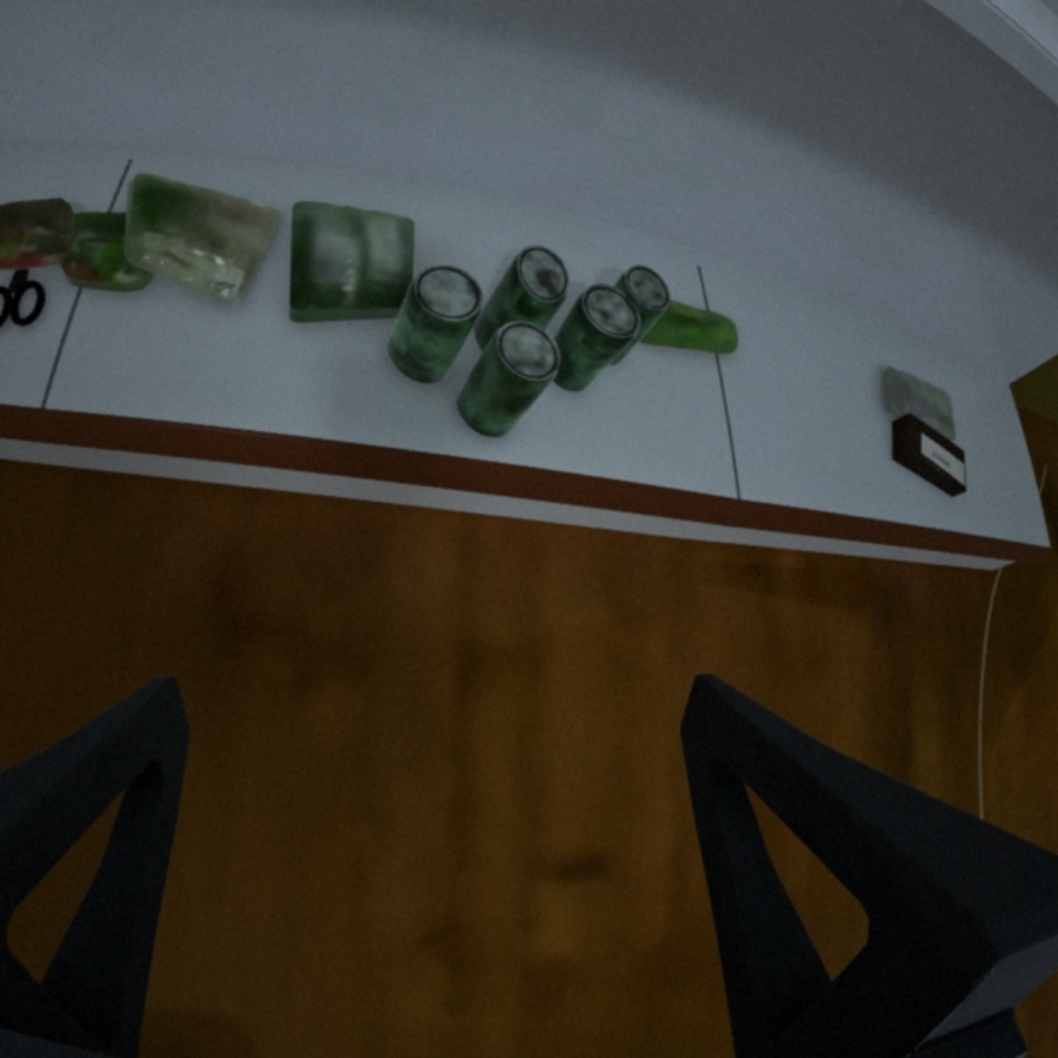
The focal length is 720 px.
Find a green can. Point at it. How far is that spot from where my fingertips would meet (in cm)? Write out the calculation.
Where the fingertips would meet: at (436, 708), depth ≈ 12.0 cm
Green can: at (594, 321), depth ≈ 61.1 cm
Forward = object depth - fingertip depth = 61.1 - 12.0 = 49.1 cm
Right of the fingertips ≈ 14.7 cm
Down from the fingertips ≈ -21.6 cm
Straight-line distance = sqrt(forward^2 + right^2 + down^2) = sqrt(49.1^2 + 14.7^2 + (-21.6)^2) = 55.6 cm
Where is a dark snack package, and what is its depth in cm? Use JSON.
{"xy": [8, 223], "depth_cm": 57.5}
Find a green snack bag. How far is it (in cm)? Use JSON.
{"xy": [367, 256], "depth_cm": 65.5}
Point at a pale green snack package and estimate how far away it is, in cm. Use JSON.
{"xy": [185, 215], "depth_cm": 61.5}
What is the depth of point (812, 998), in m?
0.08
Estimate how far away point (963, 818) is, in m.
0.06
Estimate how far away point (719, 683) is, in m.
0.11
